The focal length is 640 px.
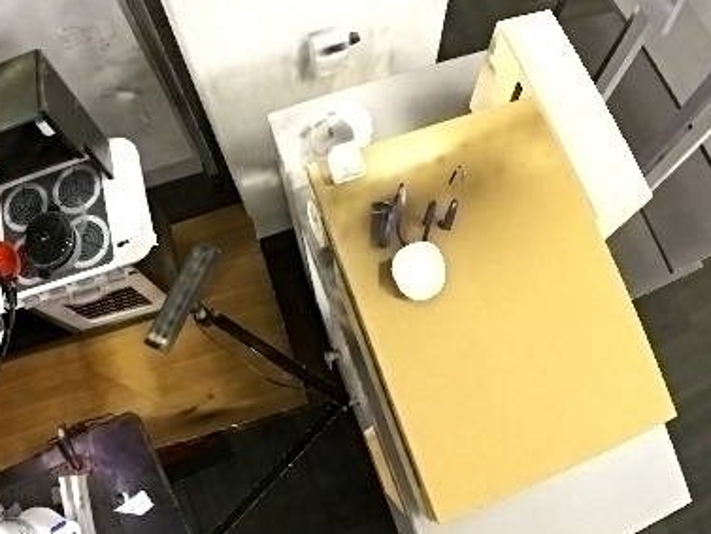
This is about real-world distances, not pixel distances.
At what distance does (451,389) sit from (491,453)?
89 mm

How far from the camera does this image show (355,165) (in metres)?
0.78

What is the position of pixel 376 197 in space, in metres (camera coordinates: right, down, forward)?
(0.026, -0.087, 0.800)

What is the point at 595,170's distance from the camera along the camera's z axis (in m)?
0.83

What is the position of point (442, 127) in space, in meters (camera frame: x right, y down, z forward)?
(0.115, -0.184, 0.828)

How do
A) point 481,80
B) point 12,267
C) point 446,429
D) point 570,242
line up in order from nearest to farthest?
1. point 446,429
2. point 570,242
3. point 481,80
4. point 12,267

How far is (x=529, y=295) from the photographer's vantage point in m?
0.77

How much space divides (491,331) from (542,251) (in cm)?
12.2

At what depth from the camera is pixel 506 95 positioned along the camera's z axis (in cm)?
96.1

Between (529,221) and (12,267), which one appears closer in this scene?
(529,221)

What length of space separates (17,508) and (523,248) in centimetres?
115.0

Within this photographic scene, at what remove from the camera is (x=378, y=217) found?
792 millimetres

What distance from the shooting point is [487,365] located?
2.438 ft

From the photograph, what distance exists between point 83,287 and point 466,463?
950mm

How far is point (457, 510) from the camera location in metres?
0.70

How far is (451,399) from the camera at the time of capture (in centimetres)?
73.2
